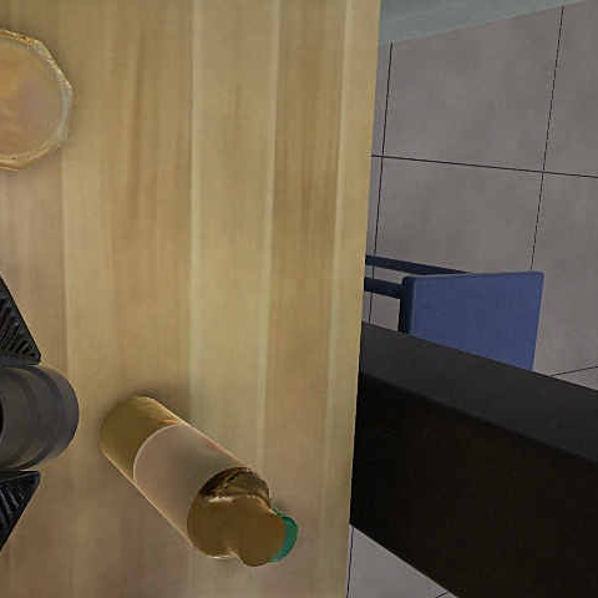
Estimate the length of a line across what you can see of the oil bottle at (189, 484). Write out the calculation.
Actual span ≈ 4.3 cm
Endpoints: (161, 513), (225, 449)
Apparent span = sqrt((225 - 161)^2 + (513 - 449)^2) = 91 px
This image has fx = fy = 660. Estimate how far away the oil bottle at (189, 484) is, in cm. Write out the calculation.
Distance from the camera = focal length * actual span / apparent span = 660 * 4.3 / 91 = 31.2 cm
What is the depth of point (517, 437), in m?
0.459
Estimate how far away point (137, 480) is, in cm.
34.8
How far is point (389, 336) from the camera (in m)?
0.741
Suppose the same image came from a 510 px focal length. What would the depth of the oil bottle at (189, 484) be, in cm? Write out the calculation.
Distance from the camera = focal length * actual span / apparent span = 510 * 4.3 / 91 = 24.1 cm
